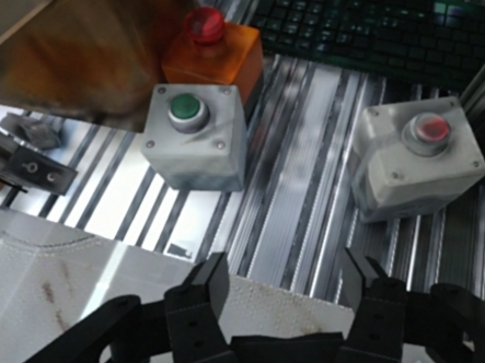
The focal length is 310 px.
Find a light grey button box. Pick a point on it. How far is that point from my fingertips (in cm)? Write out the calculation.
Where the fingertips would meet: at (285, 270), depth ≈ 15.1 cm
Light grey button box: at (410, 172), depth ≈ 21.4 cm
Ahead = object depth − fingertip depth = 21.4 − 15.1 = 6.3 cm
Right of the fingertips ≈ 8.7 cm
Down from the fingertips ≈ -5.7 cm
Total distance = √(ahead² + right² + down²) = √(6.3² + 8.7² + (-5.7)²) = 12.2 cm
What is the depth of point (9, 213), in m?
0.292
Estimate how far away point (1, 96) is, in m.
0.178
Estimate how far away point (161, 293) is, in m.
0.265
